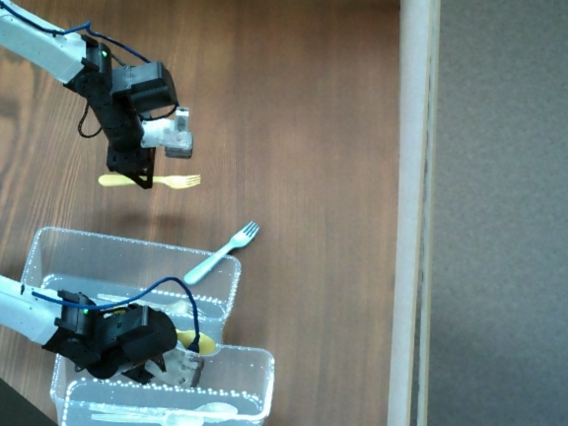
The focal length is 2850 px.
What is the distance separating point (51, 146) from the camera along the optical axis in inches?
178.77

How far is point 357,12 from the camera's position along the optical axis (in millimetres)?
4771

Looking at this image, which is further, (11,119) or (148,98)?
(11,119)

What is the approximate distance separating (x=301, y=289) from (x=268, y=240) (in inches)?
4.35

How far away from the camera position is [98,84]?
13.827ft

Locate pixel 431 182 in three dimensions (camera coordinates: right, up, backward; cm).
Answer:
(18.0, 3.7, -347.5)

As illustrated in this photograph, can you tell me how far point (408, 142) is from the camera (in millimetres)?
4207

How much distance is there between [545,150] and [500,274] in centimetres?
34.1

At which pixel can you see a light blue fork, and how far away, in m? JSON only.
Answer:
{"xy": [244, 240], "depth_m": 4.421}

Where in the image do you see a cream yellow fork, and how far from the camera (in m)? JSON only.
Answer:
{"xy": [179, 184], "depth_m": 4.423}

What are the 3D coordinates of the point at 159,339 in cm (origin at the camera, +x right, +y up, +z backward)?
(-16.8, -17.1, -384.2)

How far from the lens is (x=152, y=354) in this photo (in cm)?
386.1

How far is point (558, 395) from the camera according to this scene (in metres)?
5.187

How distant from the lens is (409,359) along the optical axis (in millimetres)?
3337

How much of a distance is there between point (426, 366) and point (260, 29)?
1.543 meters

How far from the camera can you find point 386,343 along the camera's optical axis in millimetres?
4299

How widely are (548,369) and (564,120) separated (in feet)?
2.083

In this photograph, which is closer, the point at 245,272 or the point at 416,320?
the point at 245,272

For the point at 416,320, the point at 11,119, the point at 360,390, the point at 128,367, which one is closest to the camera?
the point at 128,367
